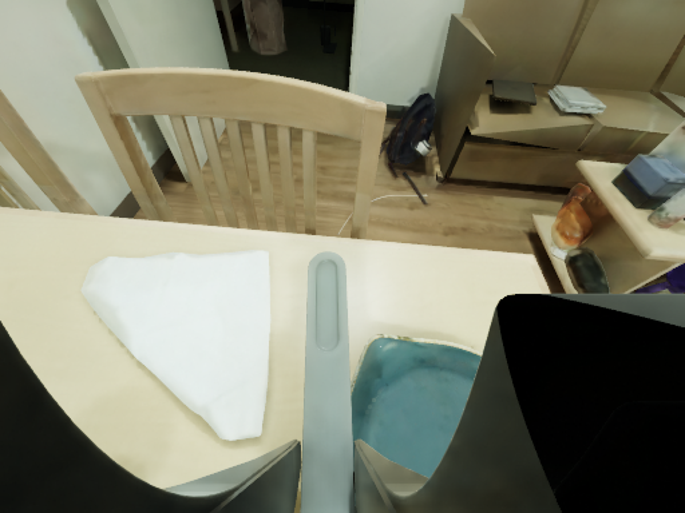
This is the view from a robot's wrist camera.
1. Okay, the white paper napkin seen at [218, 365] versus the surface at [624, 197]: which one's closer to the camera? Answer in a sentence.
It looks like the white paper napkin seen at [218, 365] is nearer.
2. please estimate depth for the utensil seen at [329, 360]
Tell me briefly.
About 11.4cm from the camera.
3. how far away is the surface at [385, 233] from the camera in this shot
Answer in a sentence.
The surface at [385, 233] sits about 141.4cm away.
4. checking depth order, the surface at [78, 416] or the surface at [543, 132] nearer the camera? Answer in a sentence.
The surface at [78, 416] is closest.
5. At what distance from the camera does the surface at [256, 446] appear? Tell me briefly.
22.6cm.
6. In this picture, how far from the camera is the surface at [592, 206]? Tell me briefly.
Somewhere near 121.6cm.
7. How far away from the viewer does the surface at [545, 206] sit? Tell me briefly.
Approximately 160.9cm.
